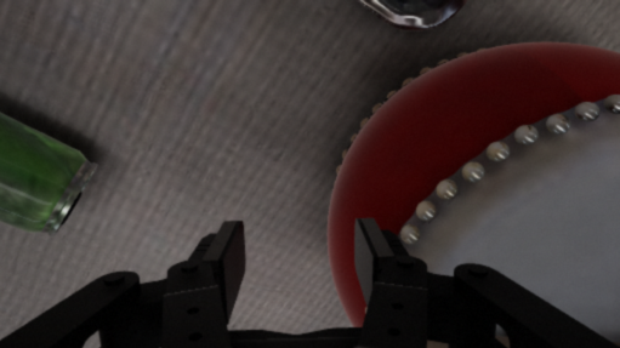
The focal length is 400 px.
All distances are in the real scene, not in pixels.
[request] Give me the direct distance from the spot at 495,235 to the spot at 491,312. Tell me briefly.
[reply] 90 mm or so.
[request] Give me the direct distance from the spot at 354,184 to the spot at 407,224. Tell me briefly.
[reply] 46 mm or so.
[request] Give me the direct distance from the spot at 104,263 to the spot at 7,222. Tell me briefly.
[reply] 96 mm or so.
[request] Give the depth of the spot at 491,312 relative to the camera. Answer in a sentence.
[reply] I'd say 94 mm.
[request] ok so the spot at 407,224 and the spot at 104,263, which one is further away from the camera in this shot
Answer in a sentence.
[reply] The spot at 104,263 lies farther out.
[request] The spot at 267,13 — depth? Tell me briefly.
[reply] Depth: 239 mm.
